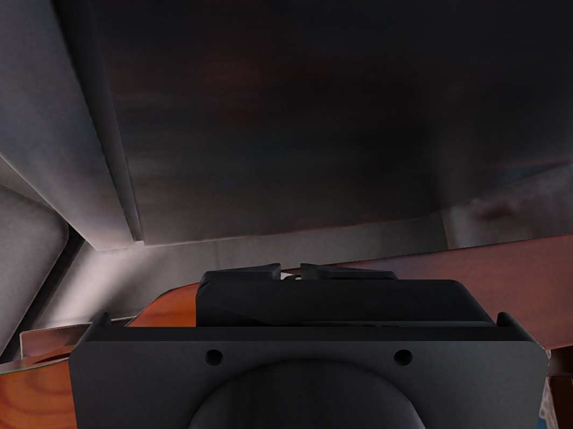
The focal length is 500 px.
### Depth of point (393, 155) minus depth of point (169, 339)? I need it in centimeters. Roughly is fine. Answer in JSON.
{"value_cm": 38}

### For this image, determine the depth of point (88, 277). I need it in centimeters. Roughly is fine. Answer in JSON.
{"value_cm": 89}

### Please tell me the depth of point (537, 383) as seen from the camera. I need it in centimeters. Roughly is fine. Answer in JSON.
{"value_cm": 11}

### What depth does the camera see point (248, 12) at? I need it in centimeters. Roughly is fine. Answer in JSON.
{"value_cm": 21}

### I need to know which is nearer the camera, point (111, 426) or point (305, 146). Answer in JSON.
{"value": "point (111, 426)"}

